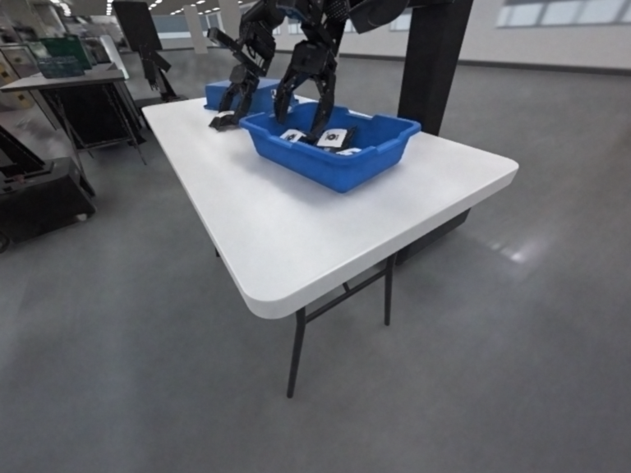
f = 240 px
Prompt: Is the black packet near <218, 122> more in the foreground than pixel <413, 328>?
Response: yes

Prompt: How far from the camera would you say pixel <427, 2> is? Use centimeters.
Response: 82.0 centimetres

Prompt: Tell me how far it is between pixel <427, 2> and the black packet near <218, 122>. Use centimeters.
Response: 81.3 centimetres

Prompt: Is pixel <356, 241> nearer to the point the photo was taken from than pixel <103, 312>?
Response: yes

